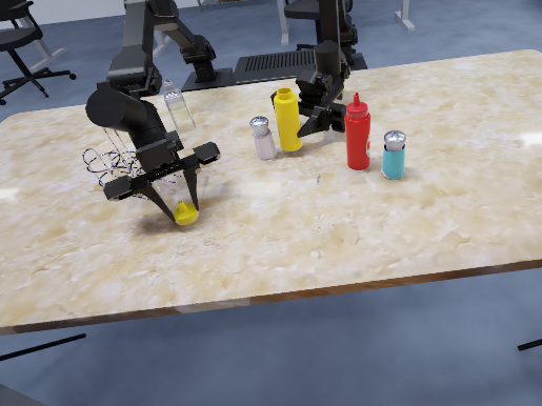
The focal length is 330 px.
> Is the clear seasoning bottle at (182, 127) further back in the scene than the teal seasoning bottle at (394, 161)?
yep
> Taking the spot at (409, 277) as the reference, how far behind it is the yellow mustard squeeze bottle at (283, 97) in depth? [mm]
153 mm
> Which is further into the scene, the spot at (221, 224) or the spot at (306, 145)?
the spot at (306, 145)
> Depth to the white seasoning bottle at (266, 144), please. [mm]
675 mm
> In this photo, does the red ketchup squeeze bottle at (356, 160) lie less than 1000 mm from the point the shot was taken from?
yep
